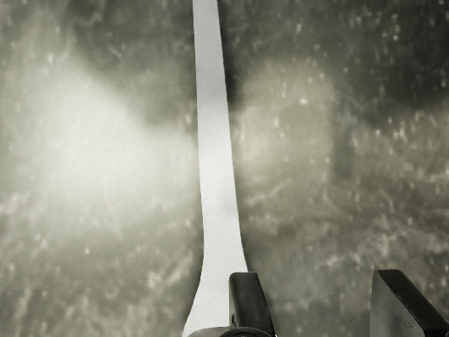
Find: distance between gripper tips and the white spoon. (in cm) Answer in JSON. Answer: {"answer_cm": 5.2}
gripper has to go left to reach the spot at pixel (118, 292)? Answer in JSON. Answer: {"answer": true}
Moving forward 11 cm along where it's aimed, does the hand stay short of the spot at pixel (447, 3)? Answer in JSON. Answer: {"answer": false}
